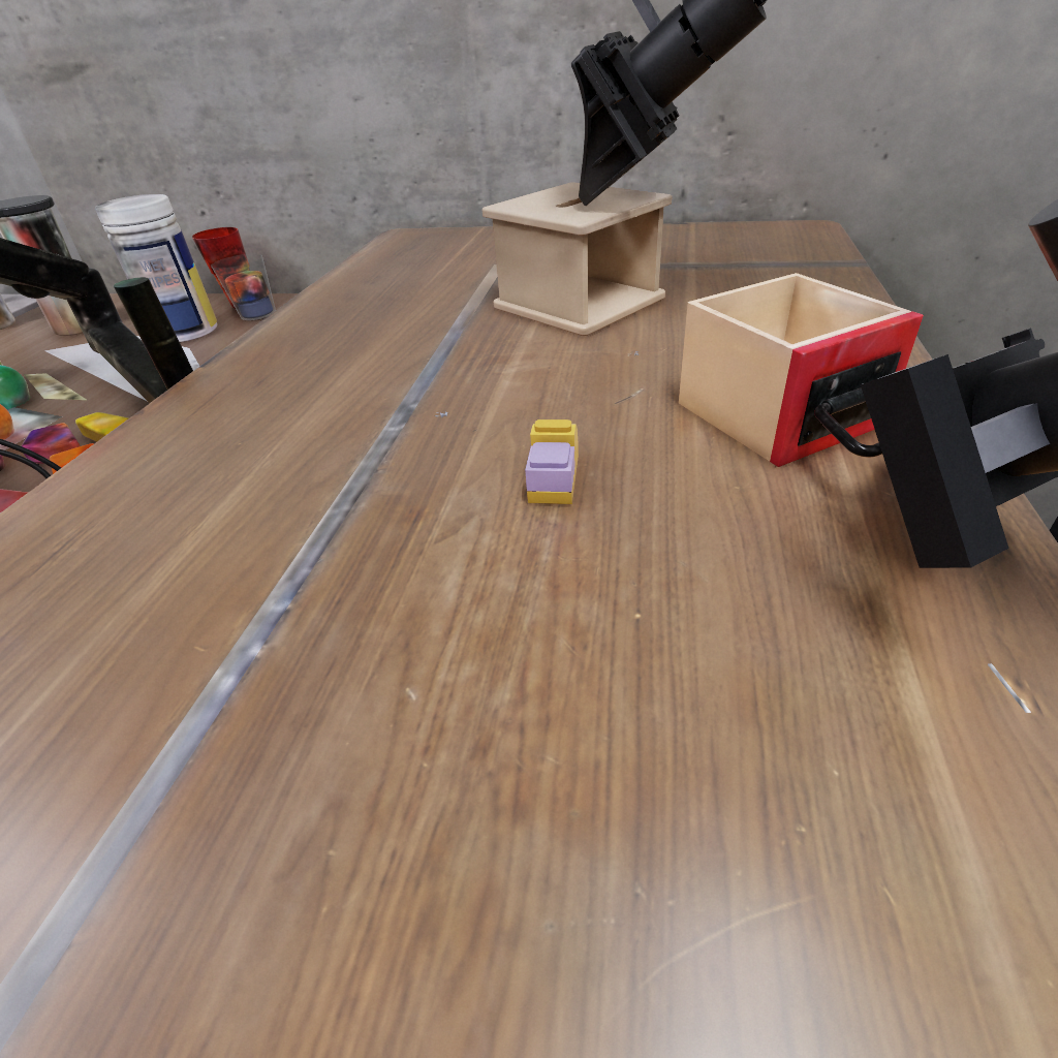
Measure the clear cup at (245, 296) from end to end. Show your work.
Real size ≈ 11.3 cm
Edges: (235, 256), (251, 320)
Apparent size = √((251 - 235)² + (320 - 256)²) = 66 px
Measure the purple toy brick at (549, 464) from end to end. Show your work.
Real size ≈ 3.6 cm
Edges: (549, 442), (549, 491)
Apparent size = 491 - 442 = 49 px
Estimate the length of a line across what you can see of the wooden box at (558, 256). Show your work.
Real size ≈ 19.0 cm
Edges: (495, 252), (660, 264)
Apparent size = √((660 - 495)² + (264 - 252)²) = 165 px
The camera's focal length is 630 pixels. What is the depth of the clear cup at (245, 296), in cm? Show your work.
Distance from the camera = focal length × real size / apparent size = 630 × 11.3 / 66 = 107.9 cm
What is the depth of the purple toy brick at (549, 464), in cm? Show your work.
Distance from the camera = focal length × real size / apparent size = 630 × 3.6 / 49 = 46.3 cm
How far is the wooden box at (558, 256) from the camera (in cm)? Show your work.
Distance from the camera = focal length × real size / apparent size = 630 × 19.0 / 165 = 72.5 cm
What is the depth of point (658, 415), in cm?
54.2
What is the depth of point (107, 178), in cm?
117.7
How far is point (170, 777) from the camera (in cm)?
30.3
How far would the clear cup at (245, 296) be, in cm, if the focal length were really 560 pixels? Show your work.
Distance from the camera = focal length × real size / apparent size = 560 × 11.3 / 66 = 95.9 cm
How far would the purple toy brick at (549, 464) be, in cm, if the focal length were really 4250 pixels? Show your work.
Distance from the camera = focal length × real size / apparent size = 4250 × 3.6 / 49 = 312.2 cm
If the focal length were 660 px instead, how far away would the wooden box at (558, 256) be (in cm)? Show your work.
Distance from the camera = focal length × real size / apparent size = 660 × 19.0 / 165 = 76.0 cm
